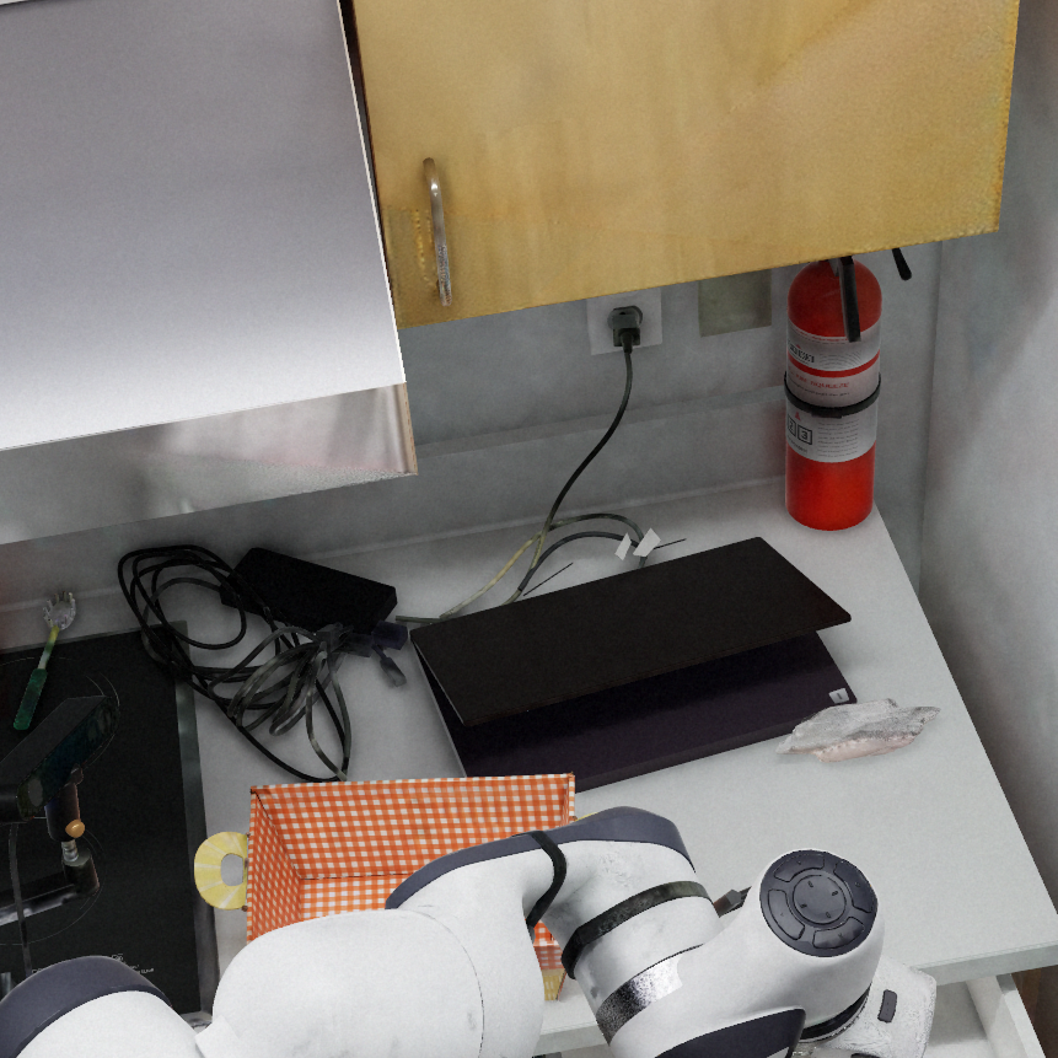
What would a ruler say the plastic bag at (815, 734) is, lengthwise (m)? Leave out the unit. 0.14
how far is the pasta server at (55, 622) from the fire extinguisher at (820, 295) in real life
Give it in m. Leave out the unit. 0.79
